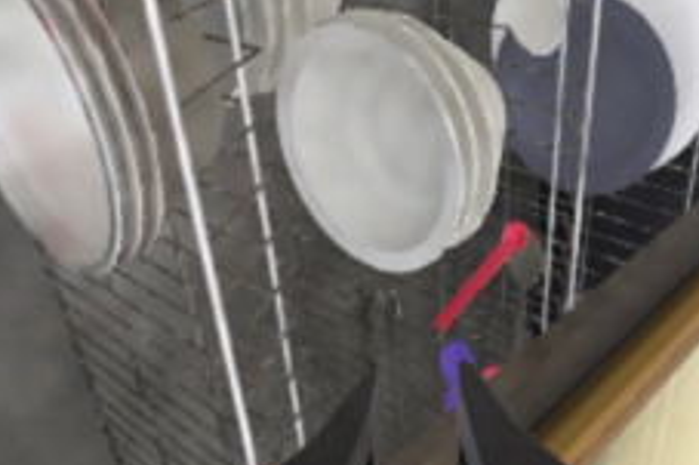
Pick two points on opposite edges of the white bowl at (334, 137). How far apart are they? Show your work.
True span ≈ 17.3 cm
Edge pixels: (311, 27), (428, 261)
Span in pixels = √((428 - 311)² + (261 - 27)²) = 262 px
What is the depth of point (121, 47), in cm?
26.4
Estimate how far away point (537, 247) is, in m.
0.914
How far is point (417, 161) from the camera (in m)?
0.562
